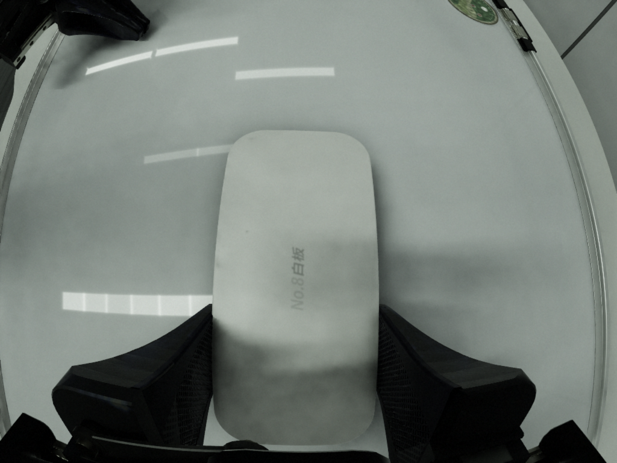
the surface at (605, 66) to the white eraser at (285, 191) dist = 0.348 m
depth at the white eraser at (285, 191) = 0.113 m
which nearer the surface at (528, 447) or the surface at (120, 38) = the surface at (528, 447)
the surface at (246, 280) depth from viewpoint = 0.102 m
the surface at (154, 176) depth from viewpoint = 0.146 m
